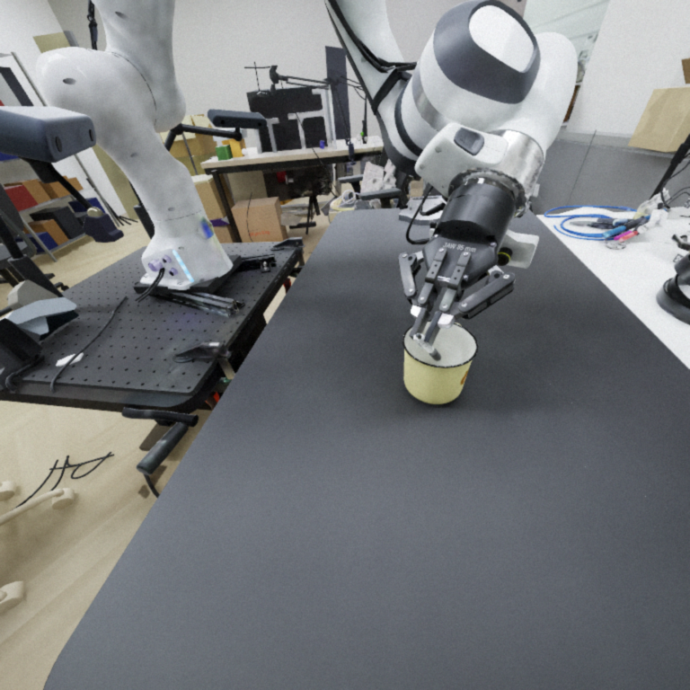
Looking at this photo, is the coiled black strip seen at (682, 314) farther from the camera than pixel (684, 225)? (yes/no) no
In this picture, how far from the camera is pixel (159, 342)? 56.3 centimeters
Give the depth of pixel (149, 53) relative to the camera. 44.9 centimeters
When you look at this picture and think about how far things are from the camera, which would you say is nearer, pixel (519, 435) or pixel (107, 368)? pixel (519, 435)
